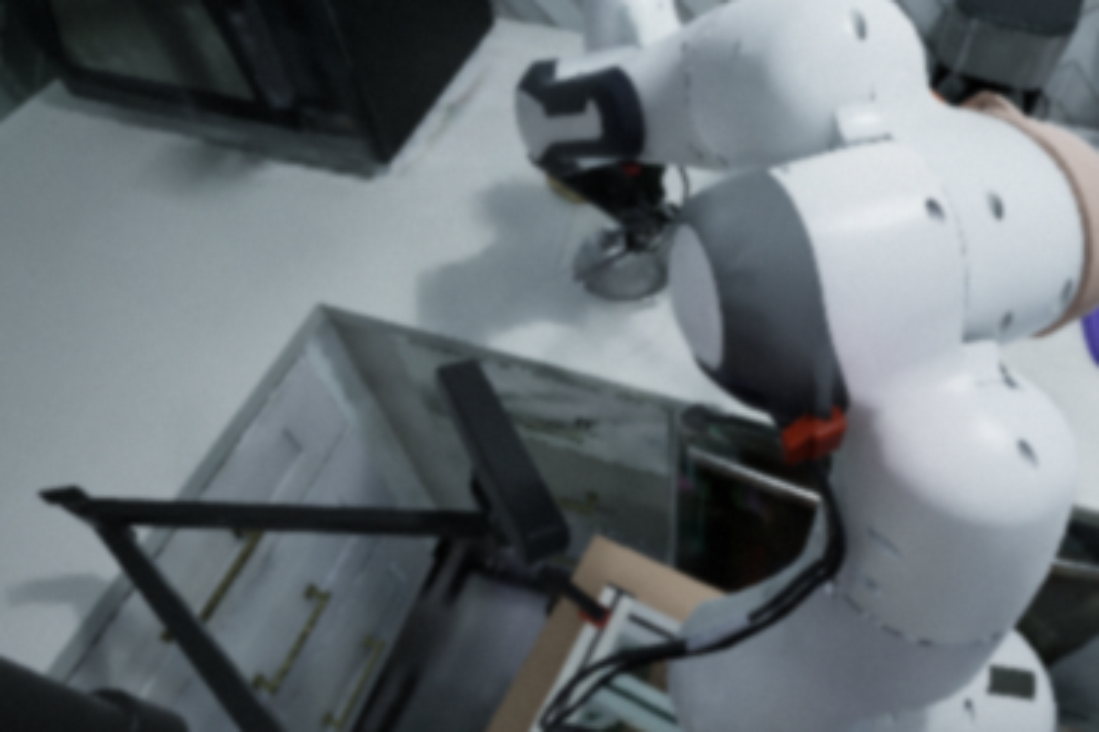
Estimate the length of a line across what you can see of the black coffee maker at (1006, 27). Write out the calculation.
True size ≈ 14.0 cm
Opposite edges: (950, 9), (1066, 48)
Size in pixels = sqrt((1066 - 950)^2 + (48 - 9)^2) = 122 px
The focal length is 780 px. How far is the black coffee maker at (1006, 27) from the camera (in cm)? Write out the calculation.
Depth = focal length * true size / size in pixels = 780 * 14.0 / 122 = 89.5 cm
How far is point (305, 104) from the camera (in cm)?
101.3
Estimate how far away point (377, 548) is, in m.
1.319
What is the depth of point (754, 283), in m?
0.307
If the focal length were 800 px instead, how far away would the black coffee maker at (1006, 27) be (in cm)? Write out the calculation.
Depth = focal length * true size / size in pixels = 800 * 14.0 / 122 = 91.8 cm
